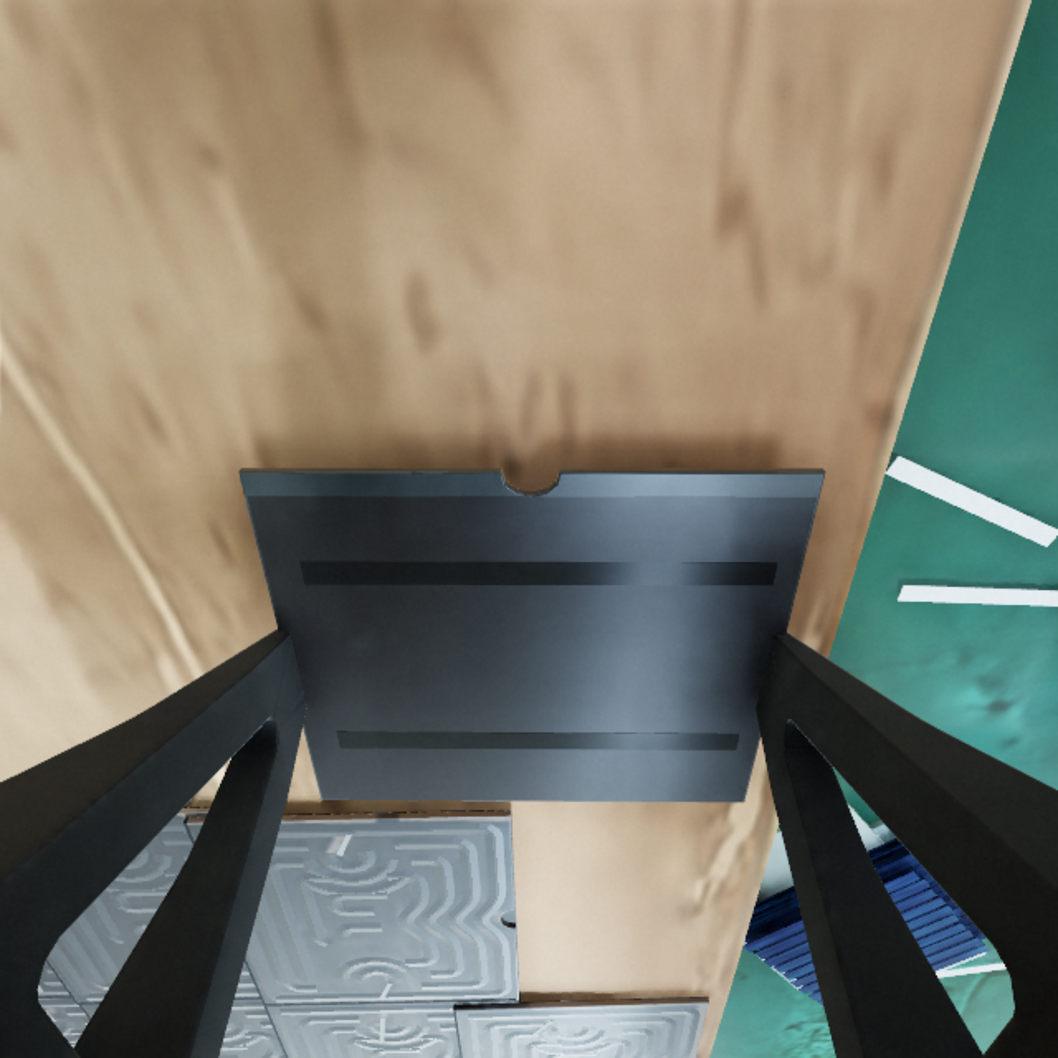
### Measure the straight-line distance from the plate near x=309, y=946 to the grey plate near x=574, y=691. Give it in centimeters.
11.6

### How far from the camera would you say the white strip near x=949, y=491 is? Give it in centimeters.
17.3

### I need the width of the grey plate near x=574, y=691. Give it in centimeters.
7.6

### Hey, which is nearer the camera, the grey plate near x=574, y=691 or the plate near x=309, y=946?
grey plate

